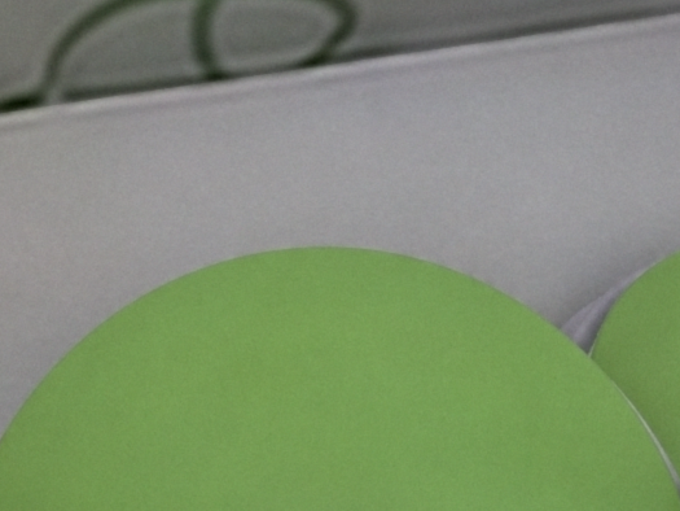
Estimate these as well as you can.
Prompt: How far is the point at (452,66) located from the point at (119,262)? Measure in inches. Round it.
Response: Approximately 4 inches.

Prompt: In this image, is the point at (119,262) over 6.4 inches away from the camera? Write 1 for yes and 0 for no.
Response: 1

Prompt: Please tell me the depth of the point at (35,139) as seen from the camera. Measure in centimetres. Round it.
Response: It's roughly 25 centimetres from the lens.

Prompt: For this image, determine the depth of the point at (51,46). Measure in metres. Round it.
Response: Approximately 0.24 metres.

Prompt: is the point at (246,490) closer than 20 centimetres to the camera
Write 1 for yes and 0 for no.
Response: 1

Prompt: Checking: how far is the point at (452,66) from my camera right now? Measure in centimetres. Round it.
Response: The depth is 26 centimetres.

